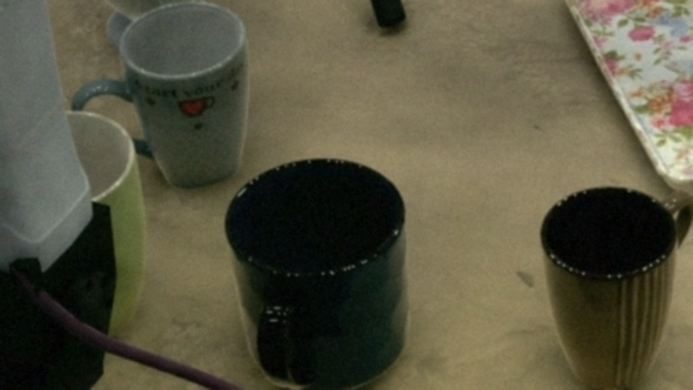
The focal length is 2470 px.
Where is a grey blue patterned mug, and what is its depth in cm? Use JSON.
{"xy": [171, 80], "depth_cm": 131.9}
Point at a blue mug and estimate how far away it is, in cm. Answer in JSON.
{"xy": [309, 239], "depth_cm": 128.1}
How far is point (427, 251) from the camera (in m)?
1.326
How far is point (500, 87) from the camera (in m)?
1.439
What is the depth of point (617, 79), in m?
1.432
